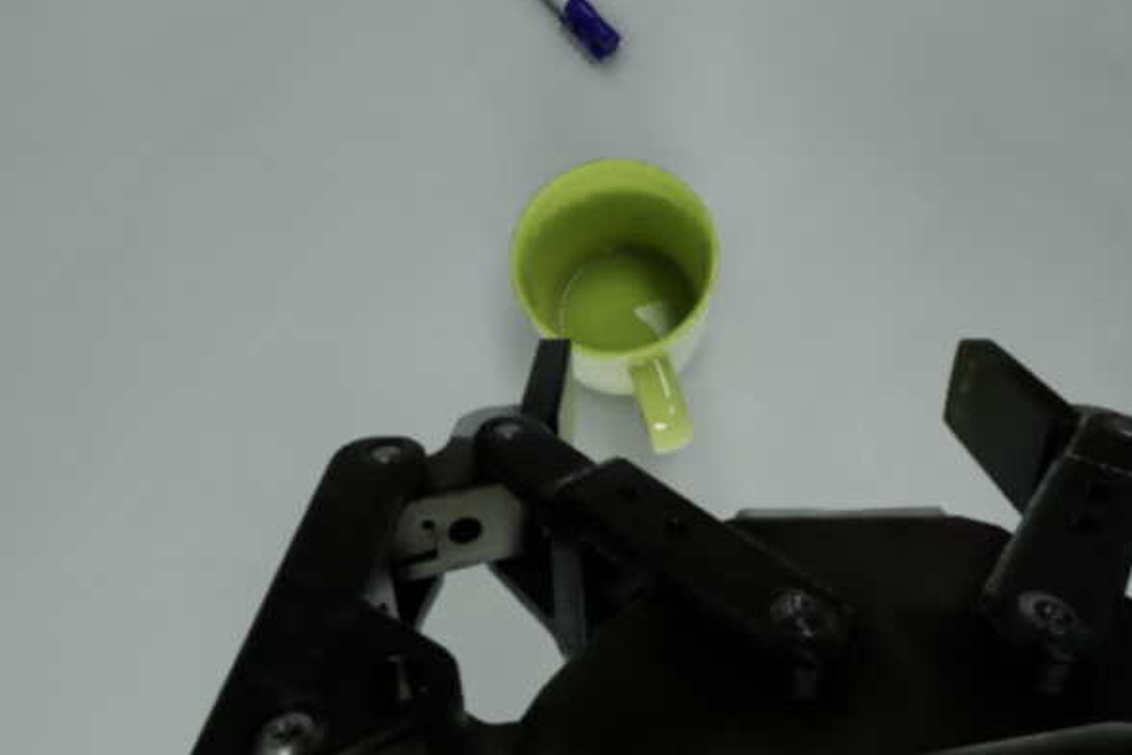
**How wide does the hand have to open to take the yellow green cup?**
Around 78 millimetres.

